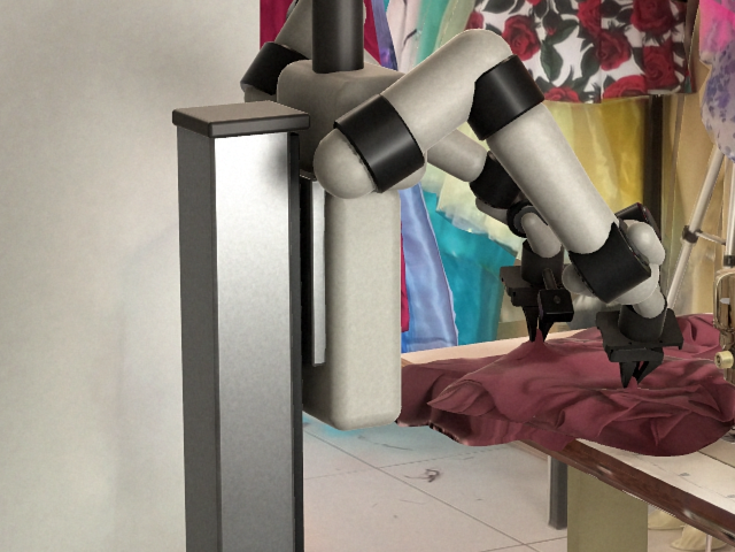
What's the distance between point (320, 306) and the tripod seen at (694, 230)?
=> About 2.22 m.
Find the distance between the tripod seen at (694, 230) and the camera.
=> About 5.33 m.
Depth estimate for point (558, 403), please.
=> About 3.57 m.
Does the gap between the lens and point (619, 350) exceed 6.8 m? (yes/no)
=> No.
From the camera, how far is point (494, 360)?
=> About 3.90 m.
How far off is point (326, 376) from whoever took this picture?
=> About 3.24 m.
Depth estimate for point (387, 74), please.
=> About 3.19 m.
So how far away from us is point (265, 451) in this picture?
=> About 3.23 m.
